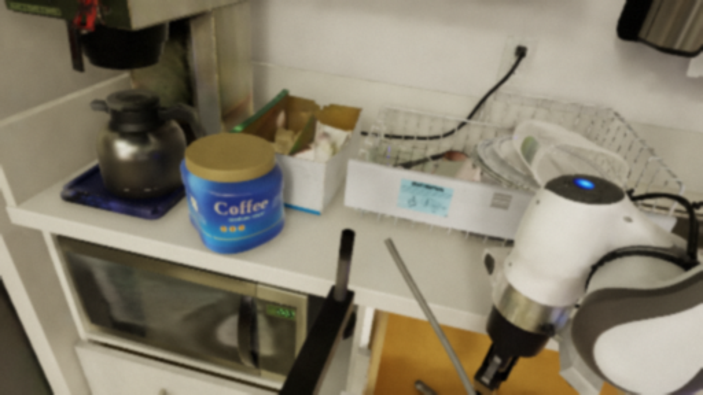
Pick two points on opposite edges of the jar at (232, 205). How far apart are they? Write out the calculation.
Physical size: about 16.2 cm
Endpoints: (188, 205), (282, 205)
Size in the image = 282 - 188 = 94 px
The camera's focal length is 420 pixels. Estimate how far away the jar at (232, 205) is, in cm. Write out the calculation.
Distance from the camera = focal length * physical size / size in the image = 420 * 16.2 / 94 = 72.4 cm
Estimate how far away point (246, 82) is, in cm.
103.3
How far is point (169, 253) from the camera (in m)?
0.742
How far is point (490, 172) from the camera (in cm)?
89.0
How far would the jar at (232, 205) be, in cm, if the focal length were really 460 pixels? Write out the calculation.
Distance from the camera = focal length * physical size / size in the image = 460 * 16.2 / 94 = 79.3 cm
